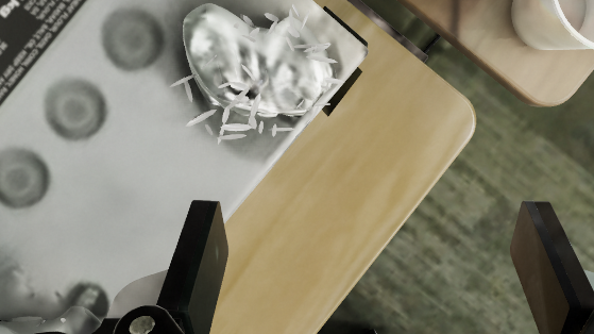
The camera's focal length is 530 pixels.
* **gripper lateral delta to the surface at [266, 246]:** Left: 3 inches
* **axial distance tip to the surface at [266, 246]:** 7 inches
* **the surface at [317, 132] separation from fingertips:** 10 inches
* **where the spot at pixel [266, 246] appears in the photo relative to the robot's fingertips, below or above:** Below
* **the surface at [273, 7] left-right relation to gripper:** Left
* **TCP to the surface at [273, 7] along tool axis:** 3 inches
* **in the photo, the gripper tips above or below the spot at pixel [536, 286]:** Above
